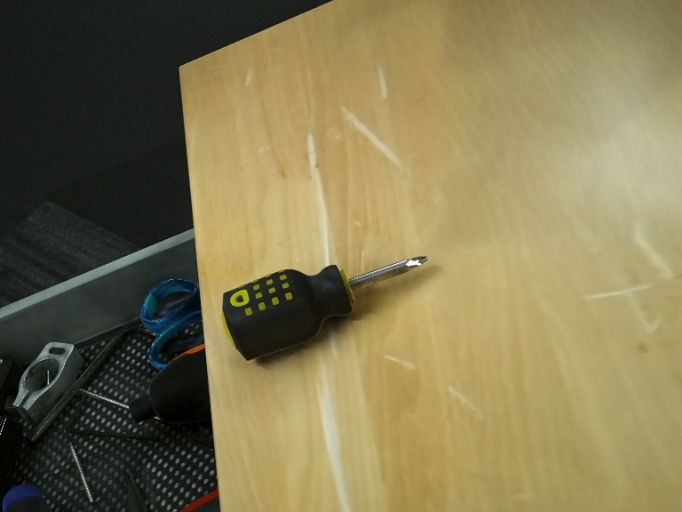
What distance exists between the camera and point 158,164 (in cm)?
256.0

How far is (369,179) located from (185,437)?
0.678 ft

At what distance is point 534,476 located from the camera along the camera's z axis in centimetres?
63.5

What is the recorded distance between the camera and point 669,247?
2.286 ft

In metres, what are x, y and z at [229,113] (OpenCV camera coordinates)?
(-0.064, -0.082, 0.911)

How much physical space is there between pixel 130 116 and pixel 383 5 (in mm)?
1812

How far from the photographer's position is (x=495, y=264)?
732mm

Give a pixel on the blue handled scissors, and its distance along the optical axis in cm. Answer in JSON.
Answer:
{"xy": [161, 292], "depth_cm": 99.1}

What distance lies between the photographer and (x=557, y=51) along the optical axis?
831 mm

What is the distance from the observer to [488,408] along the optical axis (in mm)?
670

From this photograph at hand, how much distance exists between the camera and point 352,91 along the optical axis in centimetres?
87.9

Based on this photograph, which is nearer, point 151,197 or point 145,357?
point 145,357

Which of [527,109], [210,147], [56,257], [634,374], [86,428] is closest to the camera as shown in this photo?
[634,374]

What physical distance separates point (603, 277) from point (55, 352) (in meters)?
0.422

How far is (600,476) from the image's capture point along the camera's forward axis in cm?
62.2

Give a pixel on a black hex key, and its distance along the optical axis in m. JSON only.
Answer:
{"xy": [88, 432], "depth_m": 0.952}

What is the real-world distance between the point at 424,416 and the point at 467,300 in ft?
0.220

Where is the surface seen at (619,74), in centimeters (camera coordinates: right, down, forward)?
(13.9, -9.1, 79.7)

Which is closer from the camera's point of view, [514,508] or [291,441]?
[514,508]
